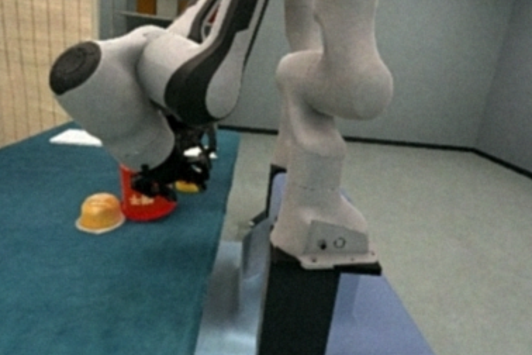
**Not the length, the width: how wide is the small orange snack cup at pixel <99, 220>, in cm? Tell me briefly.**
It's about 9.7 centimetres across.

